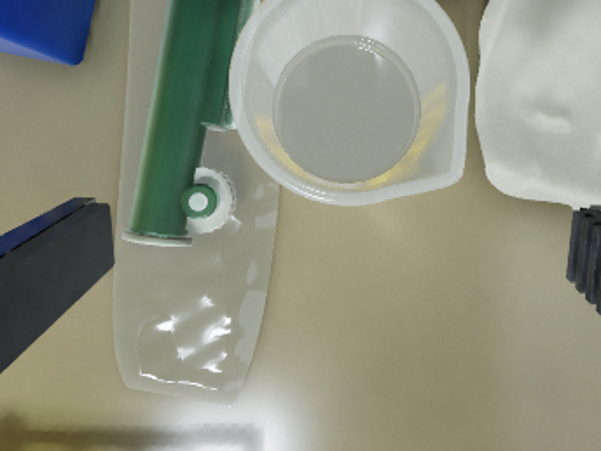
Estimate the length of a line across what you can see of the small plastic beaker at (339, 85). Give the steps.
Actual size ≈ 6.3 cm
Endpoints: (229, 85), (469, 85)
Apparent size = 469 − 229 = 240 px
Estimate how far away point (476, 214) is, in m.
0.207
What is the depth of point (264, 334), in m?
0.206
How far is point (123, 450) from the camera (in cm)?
20.4
